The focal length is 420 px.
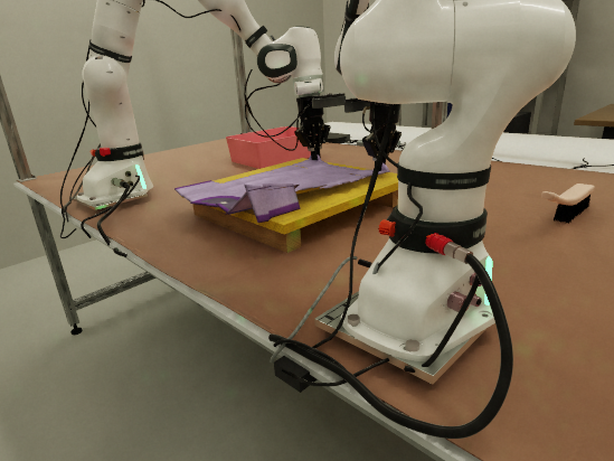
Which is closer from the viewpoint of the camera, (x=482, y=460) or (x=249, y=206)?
(x=482, y=460)

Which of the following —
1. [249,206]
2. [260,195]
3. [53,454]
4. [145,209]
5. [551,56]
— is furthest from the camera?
[53,454]

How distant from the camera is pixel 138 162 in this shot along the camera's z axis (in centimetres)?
127.2

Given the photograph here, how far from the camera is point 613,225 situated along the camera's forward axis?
0.92 metres

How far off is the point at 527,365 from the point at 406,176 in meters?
0.28

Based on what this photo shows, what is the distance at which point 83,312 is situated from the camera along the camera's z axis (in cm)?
209.5

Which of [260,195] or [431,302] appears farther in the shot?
[260,195]

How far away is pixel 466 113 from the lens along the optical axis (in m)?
0.49

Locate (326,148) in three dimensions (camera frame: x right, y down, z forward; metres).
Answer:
(0.082, -0.365, 1.904)

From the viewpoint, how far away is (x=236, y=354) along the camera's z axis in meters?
1.73

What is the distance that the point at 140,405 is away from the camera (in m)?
1.48

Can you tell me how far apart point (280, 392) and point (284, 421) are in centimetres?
13.7

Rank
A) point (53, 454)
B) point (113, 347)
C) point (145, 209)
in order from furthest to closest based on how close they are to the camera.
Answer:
point (113, 347), point (53, 454), point (145, 209)

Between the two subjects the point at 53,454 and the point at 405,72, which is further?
the point at 53,454

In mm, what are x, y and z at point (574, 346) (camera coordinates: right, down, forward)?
(347, 151, 558)

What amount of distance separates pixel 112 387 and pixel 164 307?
572 millimetres

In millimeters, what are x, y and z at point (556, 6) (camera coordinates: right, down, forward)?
(256, -231, 450)

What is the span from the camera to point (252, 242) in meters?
0.94

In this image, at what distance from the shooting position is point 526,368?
1.713 ft

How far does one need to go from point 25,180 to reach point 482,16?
1.74 metres

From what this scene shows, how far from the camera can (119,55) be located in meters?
1.21

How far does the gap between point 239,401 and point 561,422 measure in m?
1.23

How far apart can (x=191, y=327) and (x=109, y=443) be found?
0.65 metres
